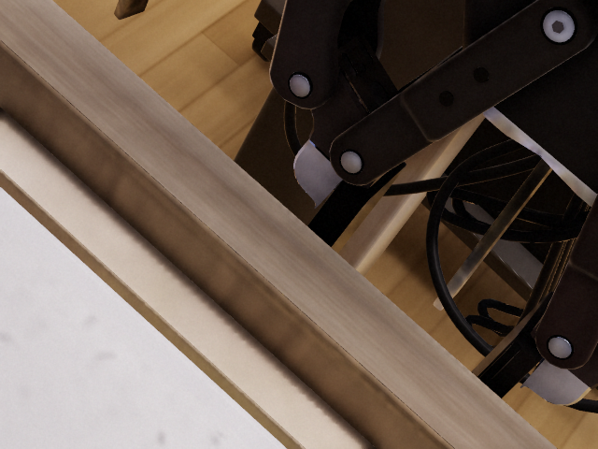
What's the camera depth reading for the point at (200, 218)? Tell me briefly. Answer: Depth: 271mm.
Say which is nearer to the lens: the point at (52, 319) or the point at (305, 181). Tell me briefly. Answer: That would be the point at (52, 319).
Along the viewing direction, how far away is the point at (104, 200)? Tell me briefly. Answer: The point at (104, 200) sits about 287mm away.
does the camera sit more than 100mm from the point at (575, 366)
(yes/no) Answer: Yes.
How far off is the point at (325, 150) from whoever took this picture? Tell me briefly. Answer: 280mm.
Is the point at (357, 276) less than 500mm away from where the picture was taken? (yes/no) Answer: Yes.
